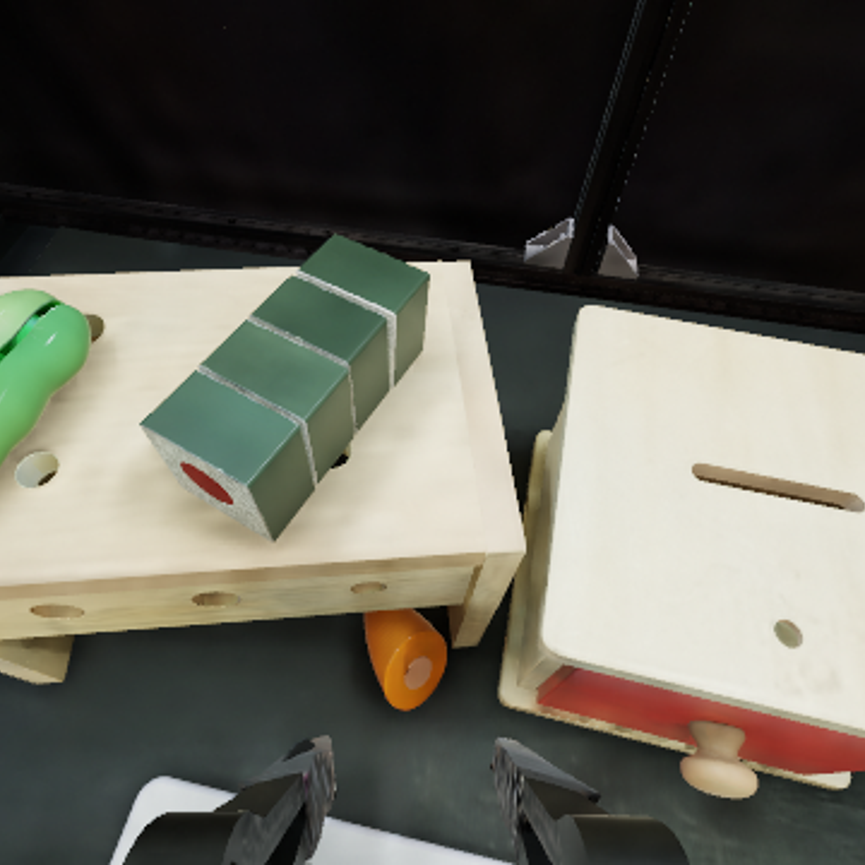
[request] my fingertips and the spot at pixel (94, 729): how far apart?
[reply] Roughly 0.160m.
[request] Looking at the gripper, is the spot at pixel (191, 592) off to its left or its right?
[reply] Left.
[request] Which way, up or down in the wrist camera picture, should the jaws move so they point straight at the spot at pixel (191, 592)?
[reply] Up.
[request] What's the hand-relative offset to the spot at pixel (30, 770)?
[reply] Left by 0.164m, down by 0.040m, forward by 0.062m.
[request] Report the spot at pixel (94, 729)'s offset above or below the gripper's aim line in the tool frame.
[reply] Down by 0.027m.
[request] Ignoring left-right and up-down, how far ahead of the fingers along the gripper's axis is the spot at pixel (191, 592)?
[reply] Roughly 0.008m.
